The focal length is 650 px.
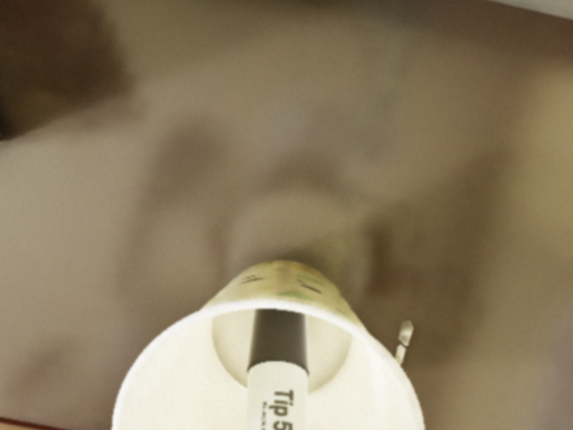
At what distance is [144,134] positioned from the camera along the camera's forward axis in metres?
0.28

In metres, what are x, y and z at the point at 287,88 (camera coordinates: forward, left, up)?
(0.270, -0.001, 0.049)

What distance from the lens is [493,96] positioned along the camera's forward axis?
26.6cm

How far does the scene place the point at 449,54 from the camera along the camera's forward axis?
0.867 feet

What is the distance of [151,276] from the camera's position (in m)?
0.28

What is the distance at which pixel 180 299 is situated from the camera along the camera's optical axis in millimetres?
287

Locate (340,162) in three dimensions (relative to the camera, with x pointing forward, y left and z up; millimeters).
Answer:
(273, -22, 20)

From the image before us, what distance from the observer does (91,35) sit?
270 millimetres

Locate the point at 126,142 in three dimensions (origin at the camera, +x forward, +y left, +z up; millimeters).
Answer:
(276, 65, 28)

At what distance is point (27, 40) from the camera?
0.27 metres

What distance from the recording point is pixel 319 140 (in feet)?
0.89

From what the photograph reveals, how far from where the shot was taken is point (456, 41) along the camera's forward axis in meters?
0.26
